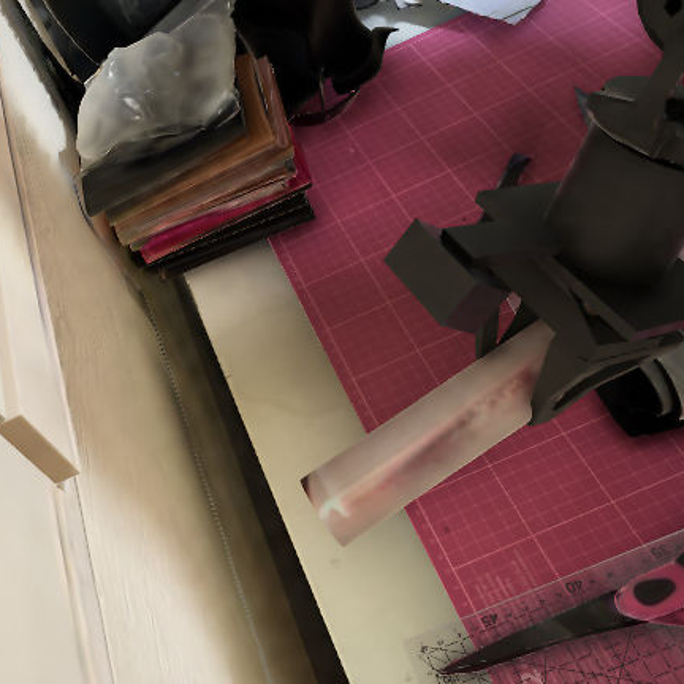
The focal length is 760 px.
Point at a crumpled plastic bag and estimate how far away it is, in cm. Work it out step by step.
Pixel: (121, 117)
Edges: (138, 41), (173, 145)
Size in pixels = sqrt((173 - 138)^2 + (145 - 41)^2) = 110 px
Actual size ≈ 8.1 cm
Distance = focal length * actual size / size in pixels = 760 * 8.1 / 110 = 56.0 cm
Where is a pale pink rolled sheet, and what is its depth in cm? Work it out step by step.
Pixel: (404, 440)
Edges: (419, 399), (464, 465)
Size in pixels = sqrt((464 - 419)^2 + (465 - 399)^2) = 80 px
Actual size ≈ 4.1 cm
Distance = focal length * actual size / size in pixels = 760 * 4.1 / 80 = 38.9 cm
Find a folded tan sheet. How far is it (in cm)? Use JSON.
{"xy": [252, 116], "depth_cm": 57.4}
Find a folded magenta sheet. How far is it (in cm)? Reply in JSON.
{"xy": [252, 203], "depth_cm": 60.3}
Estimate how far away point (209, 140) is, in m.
0.57
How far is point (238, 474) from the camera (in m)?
0.83
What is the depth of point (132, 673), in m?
0.26
